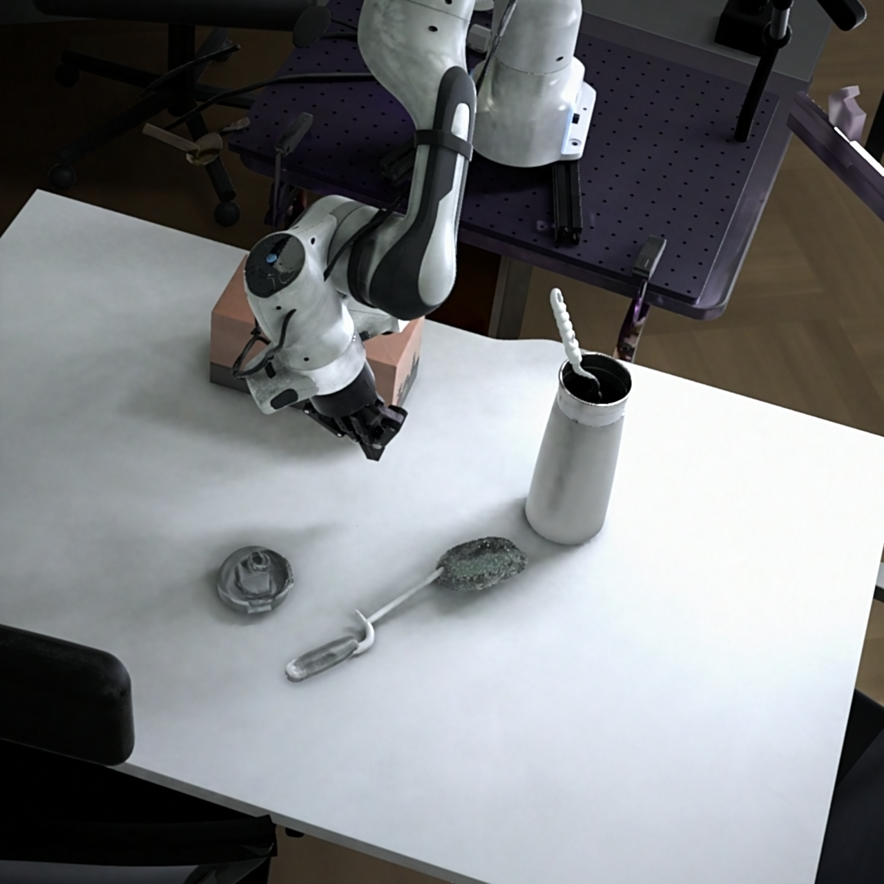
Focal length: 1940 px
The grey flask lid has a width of 9 cm.
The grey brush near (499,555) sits 219 cm from the camera.
